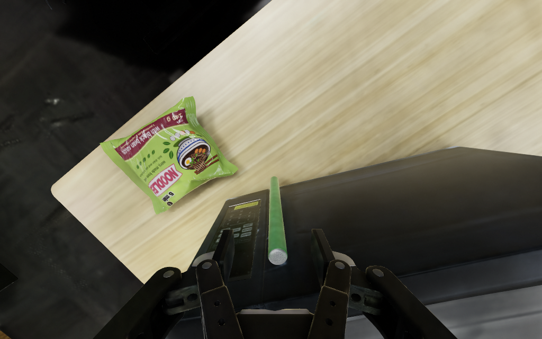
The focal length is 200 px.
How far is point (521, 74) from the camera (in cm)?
34.3
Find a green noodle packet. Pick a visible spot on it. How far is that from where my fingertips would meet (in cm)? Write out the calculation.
Where the fingertips would meet: at (273, 236), depth ≈ 16.2 cm
Green noodle packet: at (175, 162), depth ≈ 32.4 cm
Forward = object depth - fingertip depth = 32.4 - 16.2 = 16.2 cm
Right of the fingertips ≈ -15.7 cm
Down from the fingertips ≈ -6.6 cm
Distance = √(forward² + right² + down²) = √(16.2² + (-15.7)² + (-6.6)²) = 23.5 cm
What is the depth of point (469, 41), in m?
0.331
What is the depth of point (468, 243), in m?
0.147
